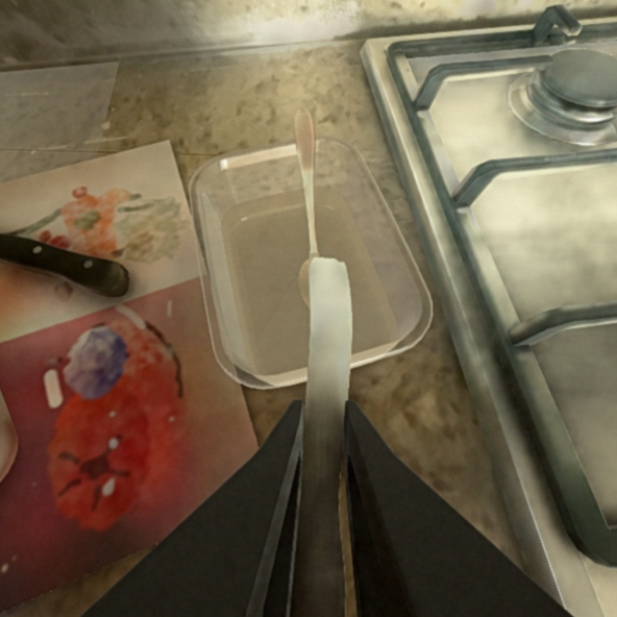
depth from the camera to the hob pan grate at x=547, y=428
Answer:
Close to 16.3 cm.
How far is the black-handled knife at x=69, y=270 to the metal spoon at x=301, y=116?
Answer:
My estimate is 18.0 cm.
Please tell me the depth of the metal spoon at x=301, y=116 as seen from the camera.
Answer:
Close to 21.4 cm.
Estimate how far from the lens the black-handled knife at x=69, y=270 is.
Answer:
Roughly 22.6 cm from the viewpoint.
